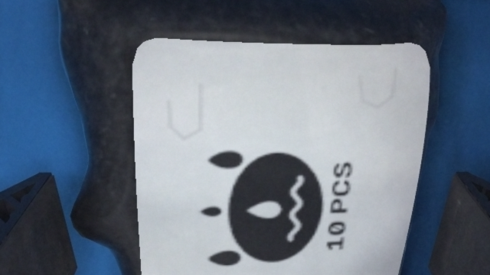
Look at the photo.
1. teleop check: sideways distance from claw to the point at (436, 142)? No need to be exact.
Measured sideways from the fingers, the position of the point at (436, 142) is 4 cm to the right.
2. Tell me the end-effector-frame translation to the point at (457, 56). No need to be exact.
The fingertips will meet the point at (457, 56) after a gripper-frame move of 5 cm to the right, 3 cm up and 1 cm forward.
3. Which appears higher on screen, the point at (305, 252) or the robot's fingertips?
The robot's fingertips are higher in the photo.
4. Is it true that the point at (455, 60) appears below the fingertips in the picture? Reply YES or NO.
NO.
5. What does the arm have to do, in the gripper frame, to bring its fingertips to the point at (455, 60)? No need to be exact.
The fingertips will meet the point at (455, 60) after a gripper-frame move of 5 cm to the right, 3 cm up and 1 cm forward.
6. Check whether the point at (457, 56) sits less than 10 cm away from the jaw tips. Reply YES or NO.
YES.
